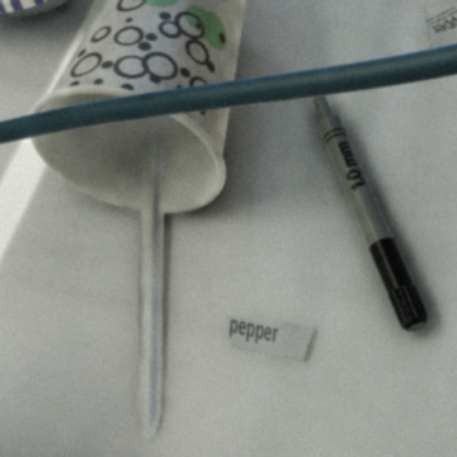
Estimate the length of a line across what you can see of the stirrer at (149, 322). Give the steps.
Physical size: about 14.9 cm
Endpoints: (148, 438), (152, 134)
Size in the image = sqrt((152 - 148)^2 + (438 - 134)^2) = 304 px
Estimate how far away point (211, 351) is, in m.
0.36
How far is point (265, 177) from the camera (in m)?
0.39
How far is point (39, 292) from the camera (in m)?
0.38
